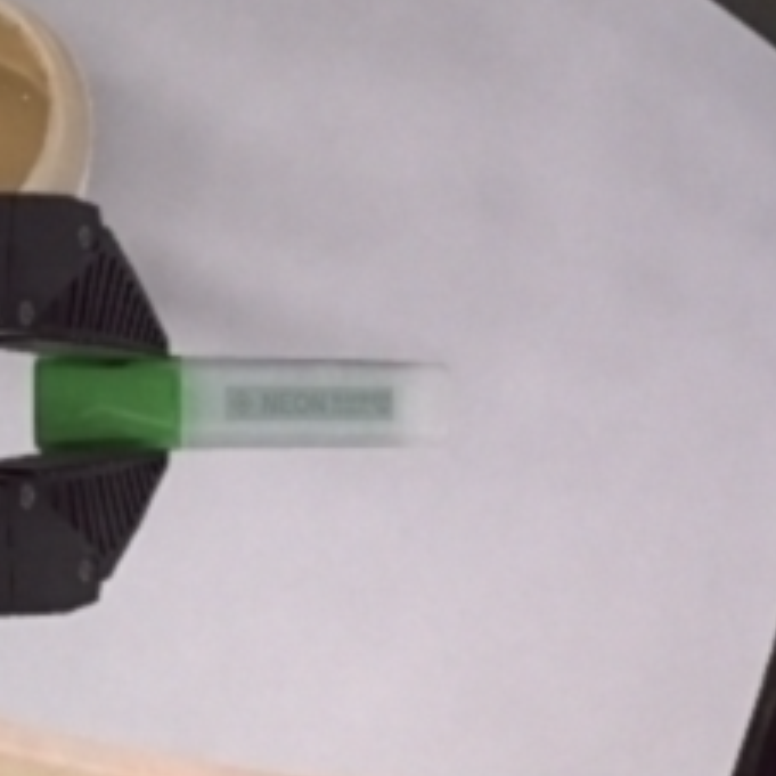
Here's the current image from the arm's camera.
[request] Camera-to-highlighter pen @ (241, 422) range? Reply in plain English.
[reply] From the lens, the highlighter pen @ (241, 422) is about 20.8 centimeters away.
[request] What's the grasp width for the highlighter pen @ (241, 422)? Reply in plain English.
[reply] A grasp on the highlighter pen @ (241, 422) requires a jaw opening of about 2.3 centimeters.
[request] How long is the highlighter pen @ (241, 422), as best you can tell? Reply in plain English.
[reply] Taking its longest dimension, the highlighter pen @ (241, 422) measures about 7.3 centimeters.
